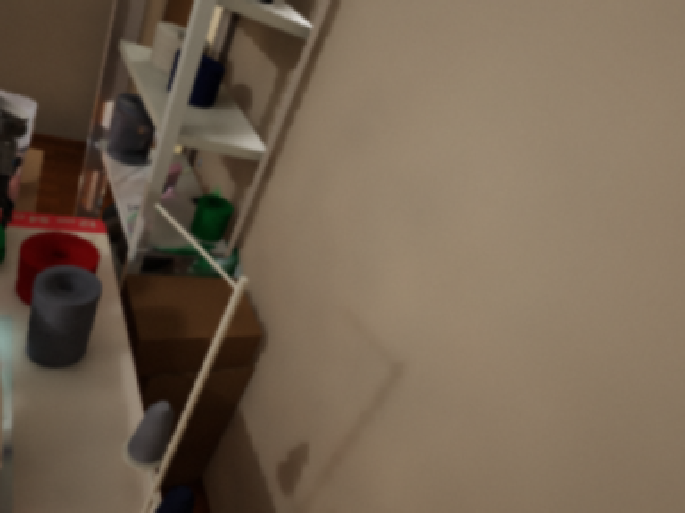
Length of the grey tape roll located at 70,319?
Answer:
About 9.2 in.
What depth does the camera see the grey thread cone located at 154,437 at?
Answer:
About 33.7 in.
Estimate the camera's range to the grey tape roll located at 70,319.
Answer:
About 40.6 in.
